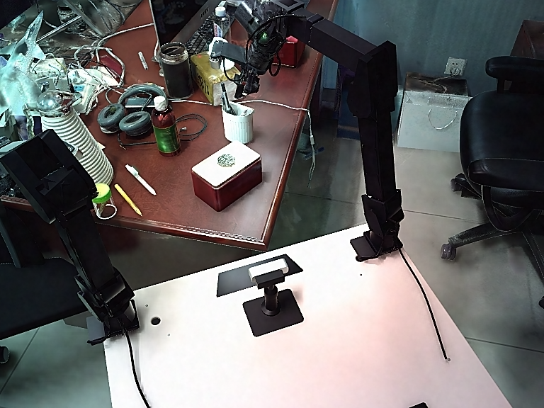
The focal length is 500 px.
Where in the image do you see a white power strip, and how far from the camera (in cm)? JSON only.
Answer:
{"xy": [78, 83], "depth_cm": 153.8}

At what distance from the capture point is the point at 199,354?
983mm

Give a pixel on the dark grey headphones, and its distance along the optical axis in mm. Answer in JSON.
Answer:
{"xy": [137, 122], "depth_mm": 1374}

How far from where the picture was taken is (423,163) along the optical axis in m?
2.359

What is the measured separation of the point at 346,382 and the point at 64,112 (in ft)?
2.712

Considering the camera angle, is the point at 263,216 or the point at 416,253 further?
the point at 416,253

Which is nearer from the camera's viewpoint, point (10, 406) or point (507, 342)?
point (10, 406)

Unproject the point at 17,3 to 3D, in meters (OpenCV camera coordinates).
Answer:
(-0.829, -0.654, 1.633)

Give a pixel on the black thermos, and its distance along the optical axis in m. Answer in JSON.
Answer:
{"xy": [172, 66], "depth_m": 1.456}

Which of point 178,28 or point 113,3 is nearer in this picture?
point 178,28

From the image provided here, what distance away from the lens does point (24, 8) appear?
5.473 ft

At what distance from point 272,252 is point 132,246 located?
0.411 metres

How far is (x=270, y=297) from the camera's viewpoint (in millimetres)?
998

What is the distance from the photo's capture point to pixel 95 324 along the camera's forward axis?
1.019m

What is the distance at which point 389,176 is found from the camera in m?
1.030

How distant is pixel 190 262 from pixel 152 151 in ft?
1.063

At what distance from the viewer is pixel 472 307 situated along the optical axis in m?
1.831

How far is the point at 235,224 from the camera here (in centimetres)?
119.5

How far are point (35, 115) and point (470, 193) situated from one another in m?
1.759

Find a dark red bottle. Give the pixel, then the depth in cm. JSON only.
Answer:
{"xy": [159, 124], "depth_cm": 127.7}

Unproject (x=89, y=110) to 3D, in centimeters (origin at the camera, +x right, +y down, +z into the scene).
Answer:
(-53.7, -27.4, 147.7)
